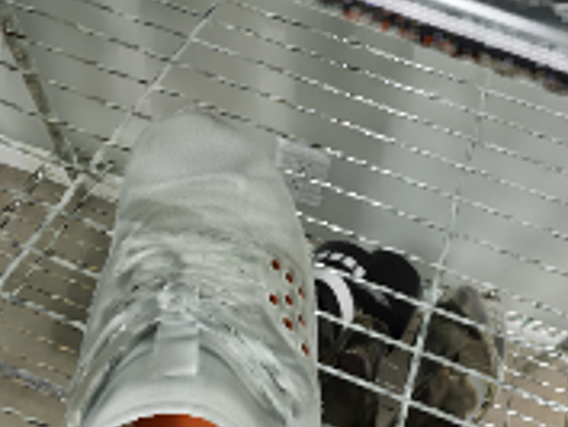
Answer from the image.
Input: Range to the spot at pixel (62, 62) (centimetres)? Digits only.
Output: 76.1
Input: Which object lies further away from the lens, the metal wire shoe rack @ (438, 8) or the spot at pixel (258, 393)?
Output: spot at pixel (258, 393)
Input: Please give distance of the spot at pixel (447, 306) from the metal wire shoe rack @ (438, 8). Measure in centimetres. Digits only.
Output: 72.1
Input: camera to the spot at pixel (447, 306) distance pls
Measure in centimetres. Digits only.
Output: 69.7
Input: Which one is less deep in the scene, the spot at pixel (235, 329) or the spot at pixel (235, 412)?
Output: spot at pixel (235, 412)
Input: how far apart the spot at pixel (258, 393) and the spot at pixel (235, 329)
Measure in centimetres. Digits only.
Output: 2.6
